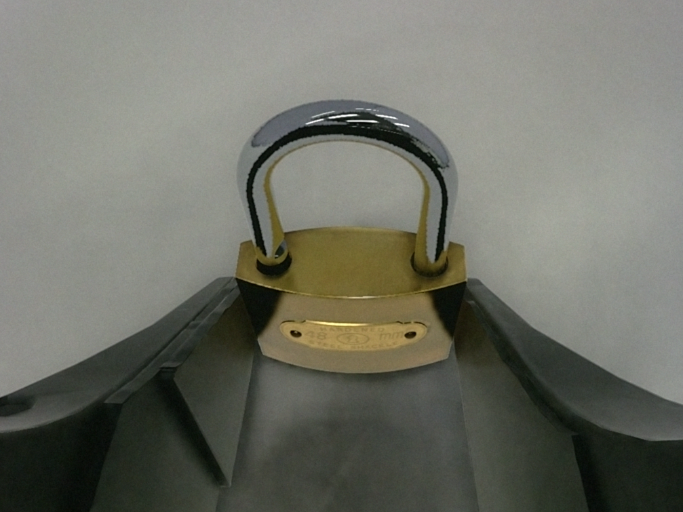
what is distance of point column 315, row 188 to the camera
A. 19 cm
B. 33 cm
A. 19 cm
What's the z-distance of point column 576, row 285 from the camera?
A. 19 cm
B. 9 cm
C. 38 cm
D. 5 cm
A. 19 cm
How far does the camera sit from the small brass padlock at column 359, row 282?
A. 26 cm
B. 13 cm
C. 18 cm
D. 9 cm
B. 13 cm
How far into the scene is point column 492, row 297, counting from the camera?
A. 42 cm
B. 23 cm
C. 13 cm
C. 13 cm
